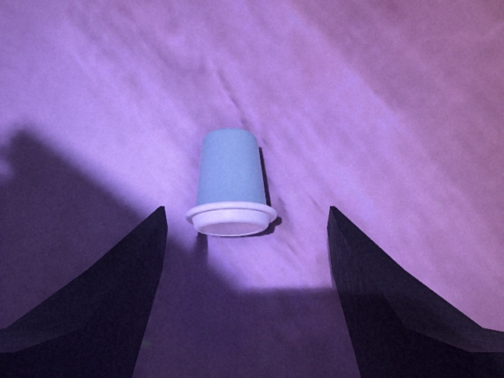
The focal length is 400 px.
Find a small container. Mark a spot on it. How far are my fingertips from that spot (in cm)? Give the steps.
Where the fingertips would meet: at (247, 221), depth ≈ 14.0 cm
Small container: at (236, 165), depth ≈ 16.1 cm
Ahead = object depth − fingertip depth = 16.1 − 14.0 = 2.1 cm
Right of the fingertips ≈ -0.5 cm
Down from the fingertips ≈ -2.1 cm
Distance = √(ahead² + right² + down²) = √(2.1² + (-0.5)² + (-2.1)²) = 3.0 cm
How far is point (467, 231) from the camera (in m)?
0.198
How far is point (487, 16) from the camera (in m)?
0.214
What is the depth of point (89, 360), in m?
0.089
